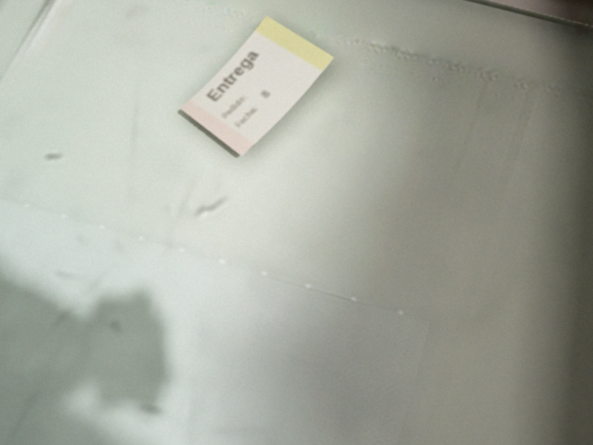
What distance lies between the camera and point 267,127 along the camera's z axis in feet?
0.864

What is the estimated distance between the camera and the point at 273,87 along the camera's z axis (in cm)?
27.1

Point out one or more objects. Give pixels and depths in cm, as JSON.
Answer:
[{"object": "delivery slip", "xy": [243, 106], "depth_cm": 26.9}]

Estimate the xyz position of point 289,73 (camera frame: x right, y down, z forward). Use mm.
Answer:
(-3, -63, 272)

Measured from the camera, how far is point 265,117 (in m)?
0.265

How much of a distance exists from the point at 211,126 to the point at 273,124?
0.026 meters

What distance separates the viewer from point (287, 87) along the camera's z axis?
0.270 meters

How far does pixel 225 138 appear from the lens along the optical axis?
0.262 meters

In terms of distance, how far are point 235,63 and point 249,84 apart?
0.013 metres

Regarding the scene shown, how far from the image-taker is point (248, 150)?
0.849 feet

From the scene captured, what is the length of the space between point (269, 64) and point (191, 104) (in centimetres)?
3.7

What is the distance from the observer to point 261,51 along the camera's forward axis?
278 mm

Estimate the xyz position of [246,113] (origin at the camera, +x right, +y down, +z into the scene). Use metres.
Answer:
(-0.021, -0.046, 0.267)

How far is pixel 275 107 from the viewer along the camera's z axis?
0.267 m

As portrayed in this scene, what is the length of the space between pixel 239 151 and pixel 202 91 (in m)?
0.036
